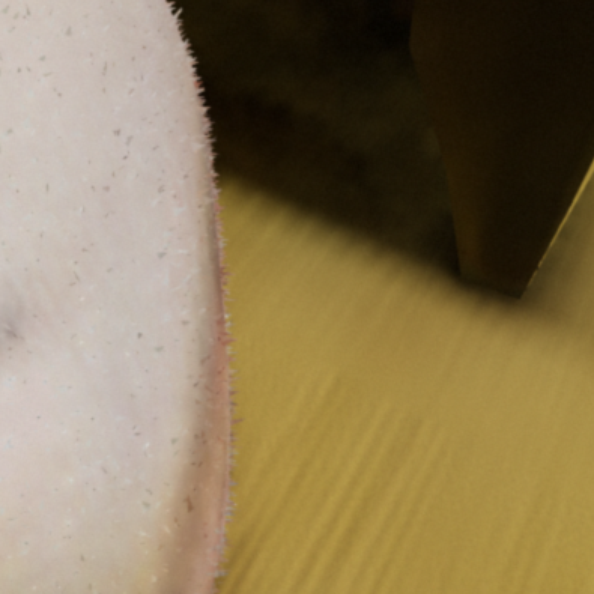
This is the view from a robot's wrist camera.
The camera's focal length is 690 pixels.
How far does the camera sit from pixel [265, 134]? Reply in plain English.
It's 27 cm away.

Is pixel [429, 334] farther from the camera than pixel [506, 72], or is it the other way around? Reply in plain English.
I'd go with pixel [429, 334].

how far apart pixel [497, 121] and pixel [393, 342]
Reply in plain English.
7 cm or so.

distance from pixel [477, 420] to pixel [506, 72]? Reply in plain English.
approx 9 cm

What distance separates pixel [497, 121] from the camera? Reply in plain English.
It's 21 cm away.

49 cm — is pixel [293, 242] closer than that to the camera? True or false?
true

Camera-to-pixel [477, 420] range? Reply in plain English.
Depth: 21 cm.

